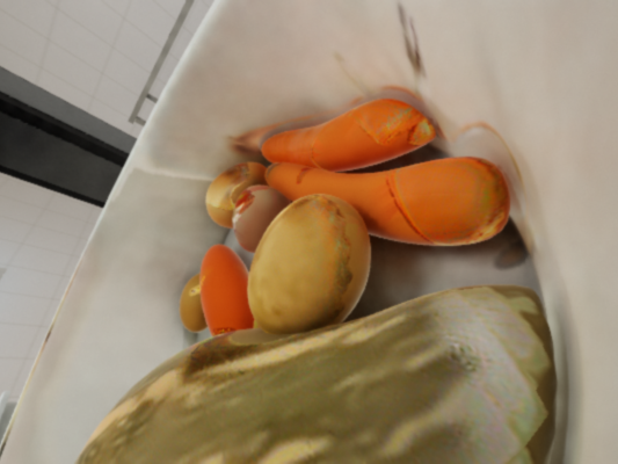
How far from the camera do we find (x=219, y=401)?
0.199 ft

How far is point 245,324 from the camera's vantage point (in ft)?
0.41

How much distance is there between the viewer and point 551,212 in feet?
0.16

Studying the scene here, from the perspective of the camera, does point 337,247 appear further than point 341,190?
No

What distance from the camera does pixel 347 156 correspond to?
119 mm

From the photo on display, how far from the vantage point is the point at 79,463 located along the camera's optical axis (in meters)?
0.07

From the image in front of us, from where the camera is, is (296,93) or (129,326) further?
(129,326)

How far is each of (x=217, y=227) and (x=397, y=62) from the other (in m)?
0.17

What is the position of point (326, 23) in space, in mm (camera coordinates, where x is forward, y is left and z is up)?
(94, -5, 77)

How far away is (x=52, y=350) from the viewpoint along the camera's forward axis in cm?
13.1

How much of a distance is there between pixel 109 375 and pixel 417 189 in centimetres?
19.6

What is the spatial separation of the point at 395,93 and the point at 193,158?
0.14 metres

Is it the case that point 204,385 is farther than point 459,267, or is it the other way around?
point 459,267

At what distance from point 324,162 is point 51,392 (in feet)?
0.63

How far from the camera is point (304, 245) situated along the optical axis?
7.6 cm

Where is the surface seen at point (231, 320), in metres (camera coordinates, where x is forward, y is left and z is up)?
(0.123, 0.040, -0.045)

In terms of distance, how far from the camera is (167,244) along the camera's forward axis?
7.49 inches
